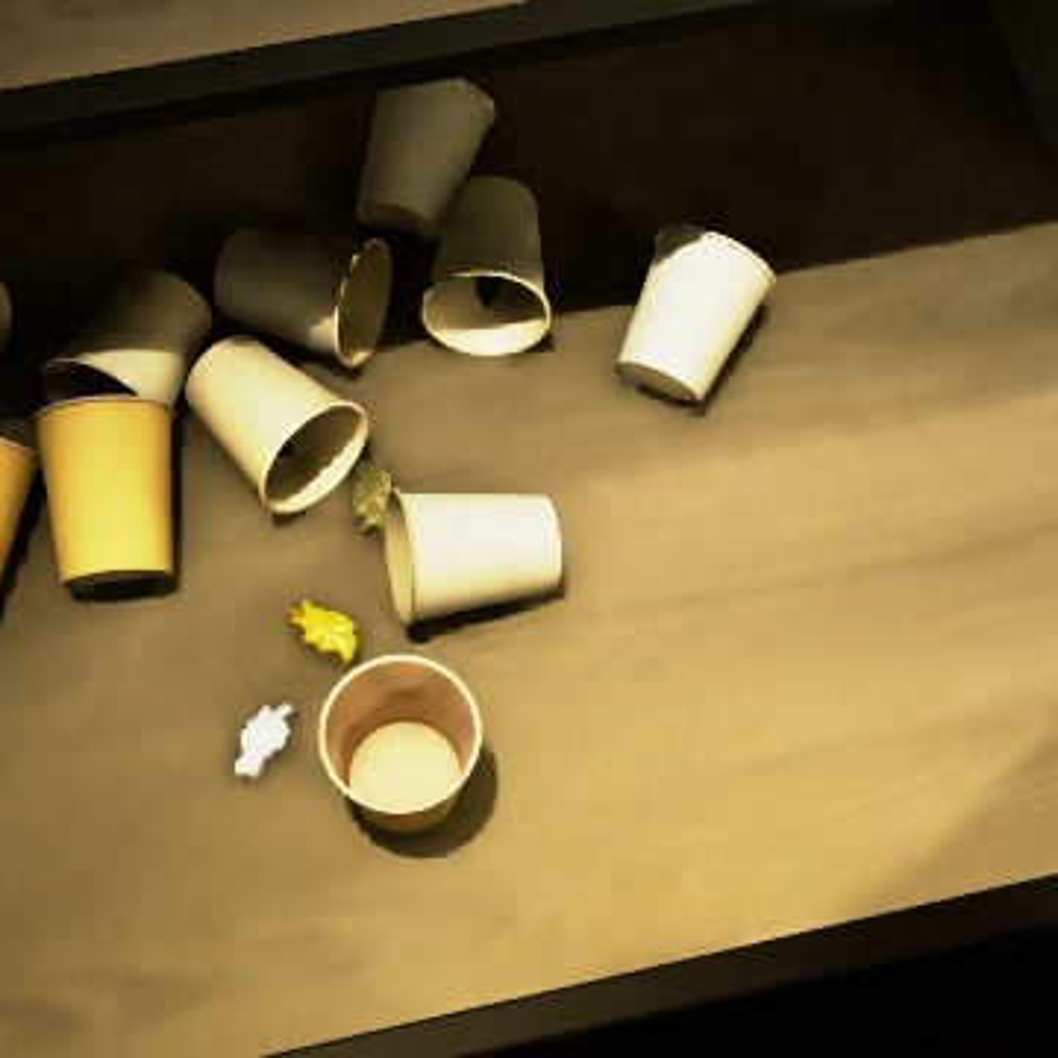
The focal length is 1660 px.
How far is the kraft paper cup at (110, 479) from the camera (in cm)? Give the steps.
Actual span ≈ 10.4 cm
Edge pixels: (99, 393), (123, 581)
Span in the image = sqrt((123 - 99)^2 + (581 - 393)^2) = 190 px
Depth = focal length * actual span / span in the image = 1660 * 10.4 / 190 = 90.9 cm
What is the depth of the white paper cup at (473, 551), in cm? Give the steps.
Actual span ≈ 6.2 cm
Edge pixels: (473, 493), (473, 608)
Span in the image = 608 - 493 = 115 px
Depth = focal length * actual span / span in the image = 1660 * 6.2 / 115 = 89.5 cm
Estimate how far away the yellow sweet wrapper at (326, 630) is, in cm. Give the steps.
Actual span ≈ 4.6 cm
Edge pixels: (288, 610), (360, 649)
Span in the image = sqrt((360 - 288)^2 + (649 - 610)^2) = 82 px
Depth = focal length * actual span / span in the image = 1660 * 4.6 / 82 = 93.1 cm
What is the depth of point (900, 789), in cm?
89.3
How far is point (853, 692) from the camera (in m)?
0.91
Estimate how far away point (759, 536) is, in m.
0.95
